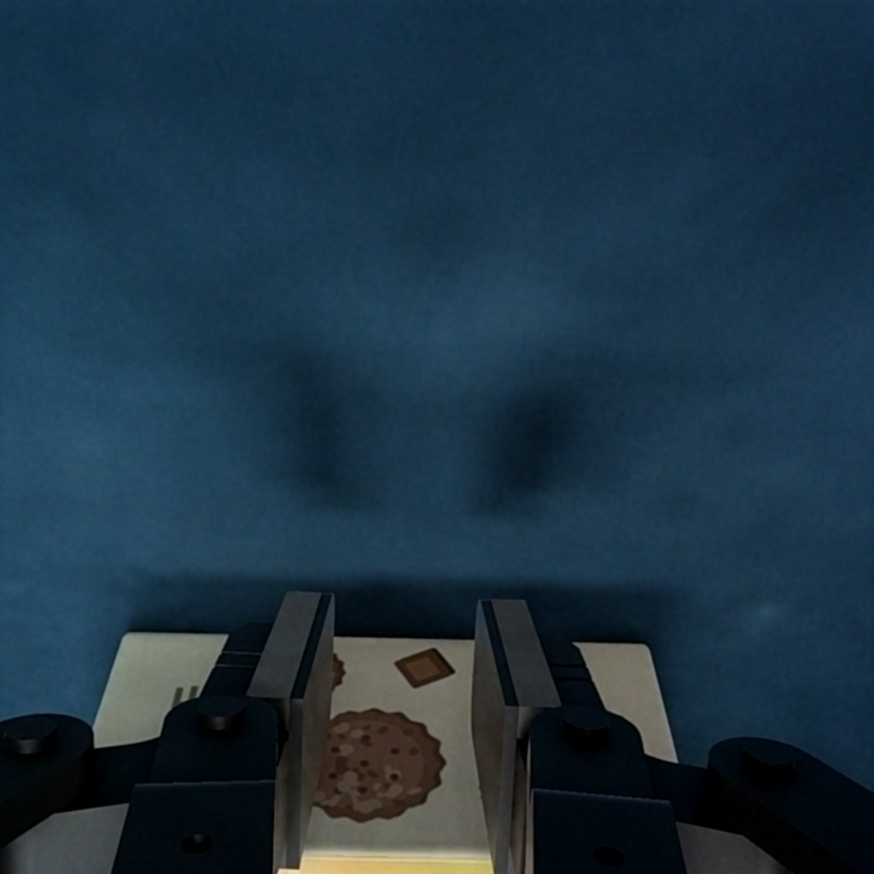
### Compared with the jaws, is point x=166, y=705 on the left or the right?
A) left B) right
A) left

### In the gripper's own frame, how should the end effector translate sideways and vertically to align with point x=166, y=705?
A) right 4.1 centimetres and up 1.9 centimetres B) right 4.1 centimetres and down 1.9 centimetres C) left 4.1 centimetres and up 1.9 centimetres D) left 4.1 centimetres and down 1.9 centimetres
D) left 4.1 centimetres and down 1.9 centimetres

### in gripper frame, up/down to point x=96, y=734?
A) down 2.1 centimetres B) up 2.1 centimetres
A) down 2.1 centimetres

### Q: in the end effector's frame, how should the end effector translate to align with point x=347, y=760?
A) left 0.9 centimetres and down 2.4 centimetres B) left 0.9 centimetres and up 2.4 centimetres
A) left 0.9 centimetres and down 2.4 centimetres

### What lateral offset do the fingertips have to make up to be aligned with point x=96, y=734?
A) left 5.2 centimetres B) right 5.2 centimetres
A) left 5.2 centimetres

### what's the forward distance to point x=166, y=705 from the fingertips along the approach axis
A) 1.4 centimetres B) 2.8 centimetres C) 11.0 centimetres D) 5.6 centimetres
B) 2.8 centimetres

